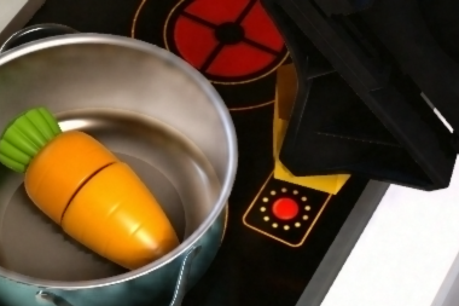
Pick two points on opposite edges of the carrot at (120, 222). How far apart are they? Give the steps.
Actual size ~ 3.3 cm
Edge pixels: (89, 248), (152, 196)
Size in pixels = sqrt((152 - 89)**2 + (248 - 196)**2) = 82 px
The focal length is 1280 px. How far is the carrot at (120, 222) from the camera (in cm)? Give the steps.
Depth = focal length * actual size / size in pixels = 1280 * 3.3 / 82 = 51.5 cm
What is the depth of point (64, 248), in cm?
53.5
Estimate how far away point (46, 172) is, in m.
0.511
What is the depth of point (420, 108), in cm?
44.1
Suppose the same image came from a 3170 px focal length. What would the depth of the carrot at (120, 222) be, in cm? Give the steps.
Depth = focal length * actual size / size in pixels = 3170 * 3.3 / 82 = 127.6 cm
